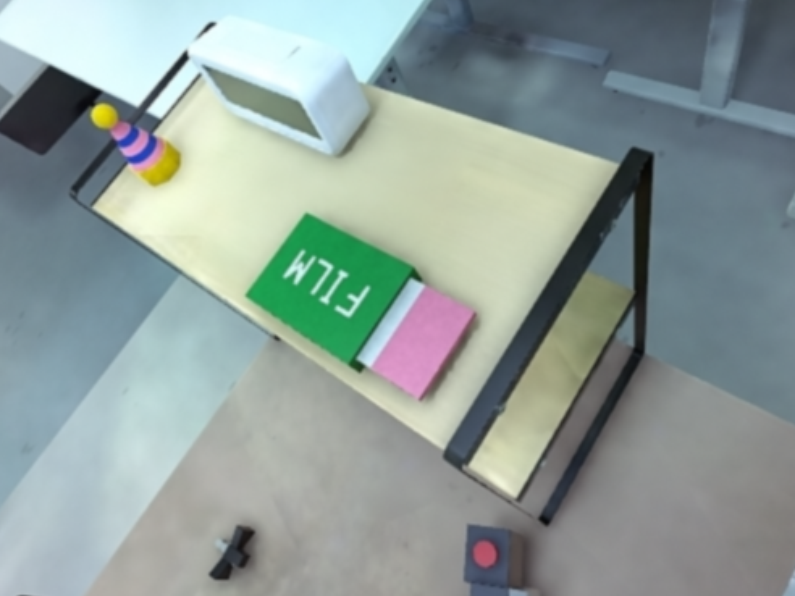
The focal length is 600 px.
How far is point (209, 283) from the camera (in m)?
0.43
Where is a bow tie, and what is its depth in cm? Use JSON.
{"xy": [238, 558], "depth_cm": 66.3}
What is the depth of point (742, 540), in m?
0.53
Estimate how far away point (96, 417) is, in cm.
194.8
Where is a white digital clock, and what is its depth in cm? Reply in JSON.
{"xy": [233, 54], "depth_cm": 42.0}
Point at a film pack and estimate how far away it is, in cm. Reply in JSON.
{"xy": [323, 270], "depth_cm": 37.6}
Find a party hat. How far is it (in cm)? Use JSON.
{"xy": [144, 147], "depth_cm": 47.3}
